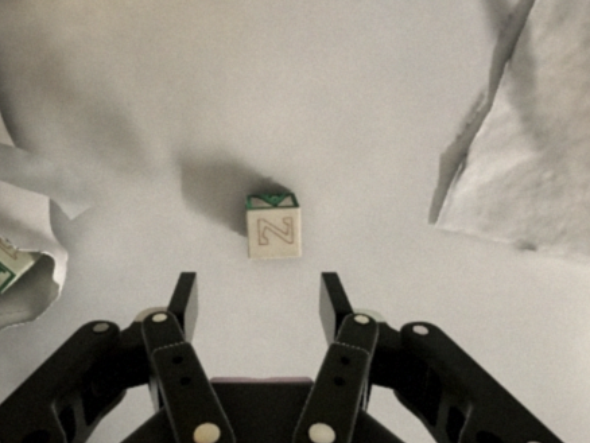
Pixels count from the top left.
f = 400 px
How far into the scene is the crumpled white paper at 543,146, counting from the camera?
0.256 m.
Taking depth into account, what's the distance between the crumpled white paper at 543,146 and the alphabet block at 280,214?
0.164 m.
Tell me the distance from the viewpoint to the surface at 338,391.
0.107 m.
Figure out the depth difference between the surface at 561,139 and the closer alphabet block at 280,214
0.034 m.
